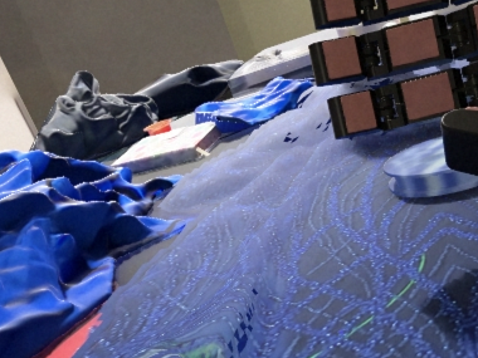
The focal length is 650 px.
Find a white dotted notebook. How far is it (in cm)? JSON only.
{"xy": [180, 145], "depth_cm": 94.2}
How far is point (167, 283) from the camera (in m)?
0.525
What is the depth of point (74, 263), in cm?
60.6
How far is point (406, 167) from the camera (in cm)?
53.2
